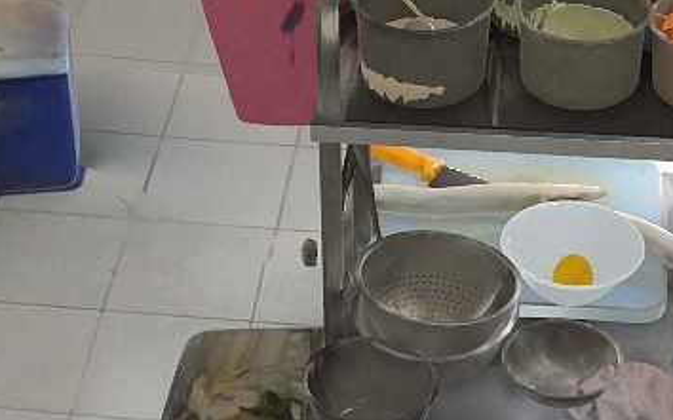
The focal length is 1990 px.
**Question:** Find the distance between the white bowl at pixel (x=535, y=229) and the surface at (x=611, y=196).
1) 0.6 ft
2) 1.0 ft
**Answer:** 1) 0.6 ft

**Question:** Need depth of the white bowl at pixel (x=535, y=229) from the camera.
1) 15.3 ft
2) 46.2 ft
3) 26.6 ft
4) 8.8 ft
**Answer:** 4) 8.8 ft

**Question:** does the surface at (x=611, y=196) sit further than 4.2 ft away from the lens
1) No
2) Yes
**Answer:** 2) Yes

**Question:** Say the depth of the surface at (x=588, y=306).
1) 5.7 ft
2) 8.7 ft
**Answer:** 2) 8.7 ft

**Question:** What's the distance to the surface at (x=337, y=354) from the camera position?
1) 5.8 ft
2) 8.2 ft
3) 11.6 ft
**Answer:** 2) 8.2 ft

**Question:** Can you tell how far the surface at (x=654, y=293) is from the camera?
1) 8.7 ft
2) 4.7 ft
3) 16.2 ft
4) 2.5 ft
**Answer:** 1) 8.7 ft

